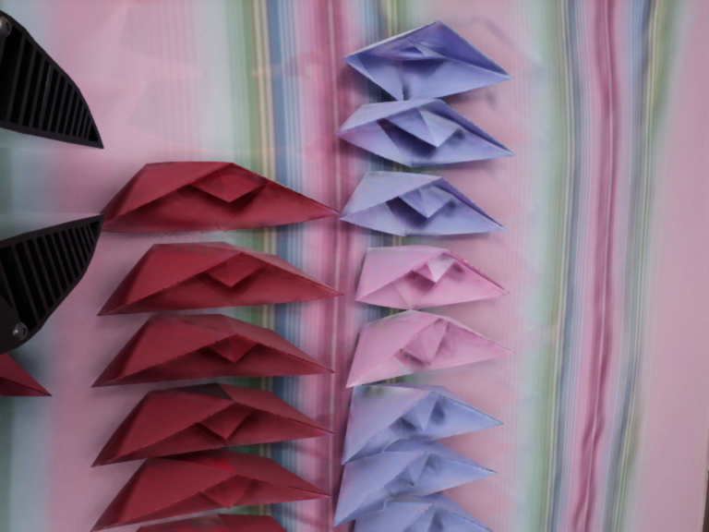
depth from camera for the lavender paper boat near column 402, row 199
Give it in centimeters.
28.6
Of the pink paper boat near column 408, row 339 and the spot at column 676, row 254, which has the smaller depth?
pink paper boat near column 408, row 339
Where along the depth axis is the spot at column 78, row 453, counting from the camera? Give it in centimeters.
25.0
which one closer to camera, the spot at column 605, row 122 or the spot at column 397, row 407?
spot at column 397, row 407
